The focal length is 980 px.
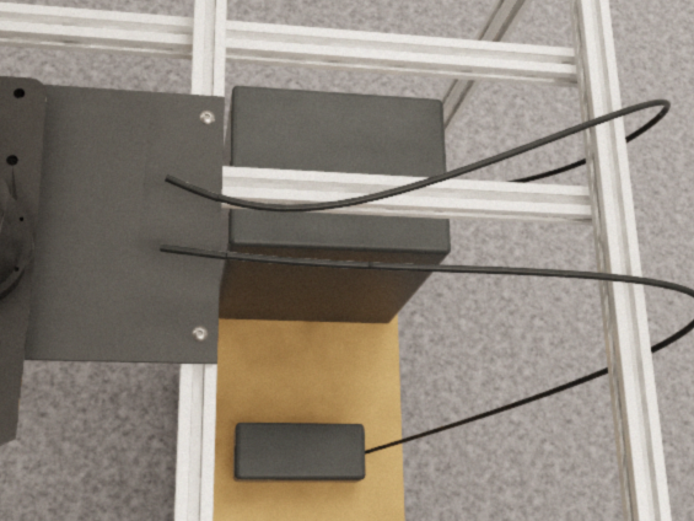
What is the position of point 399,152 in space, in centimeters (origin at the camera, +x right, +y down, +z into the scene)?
(5.0, -10.1, 92.5)

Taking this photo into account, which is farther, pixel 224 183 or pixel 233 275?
pixel 233 275

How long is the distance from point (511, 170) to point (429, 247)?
478mm

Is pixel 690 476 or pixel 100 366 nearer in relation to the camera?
pixel 100 366

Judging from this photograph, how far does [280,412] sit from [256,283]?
18.5 cm

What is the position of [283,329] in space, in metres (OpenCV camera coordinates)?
(-0.073, 0.079, 1.122)

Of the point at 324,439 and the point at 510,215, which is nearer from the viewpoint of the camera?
the point at 510,215

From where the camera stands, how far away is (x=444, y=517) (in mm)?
1176

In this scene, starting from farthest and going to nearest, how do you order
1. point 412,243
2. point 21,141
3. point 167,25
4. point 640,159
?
point 640,159 → point 412,243 → point 167,25 → point 21,141

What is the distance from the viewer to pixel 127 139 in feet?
1.843

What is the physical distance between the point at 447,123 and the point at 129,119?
520 mm

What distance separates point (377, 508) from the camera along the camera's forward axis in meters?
1.079

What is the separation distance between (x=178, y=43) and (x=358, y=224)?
12.58 inches

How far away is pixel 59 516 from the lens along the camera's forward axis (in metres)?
1.101

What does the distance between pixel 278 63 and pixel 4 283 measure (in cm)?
24.0

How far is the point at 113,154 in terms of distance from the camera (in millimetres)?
558

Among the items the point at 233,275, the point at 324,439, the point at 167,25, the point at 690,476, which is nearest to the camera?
the point at 167,25

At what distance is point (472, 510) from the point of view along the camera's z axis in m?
1.185

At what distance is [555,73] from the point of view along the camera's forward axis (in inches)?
25.98

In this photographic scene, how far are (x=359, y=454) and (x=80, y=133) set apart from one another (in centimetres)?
59.6

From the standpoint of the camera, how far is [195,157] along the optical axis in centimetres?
56.8

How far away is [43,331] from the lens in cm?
52.2

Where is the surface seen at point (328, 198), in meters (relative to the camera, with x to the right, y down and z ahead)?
(-0.011, -0.038, 0.600)
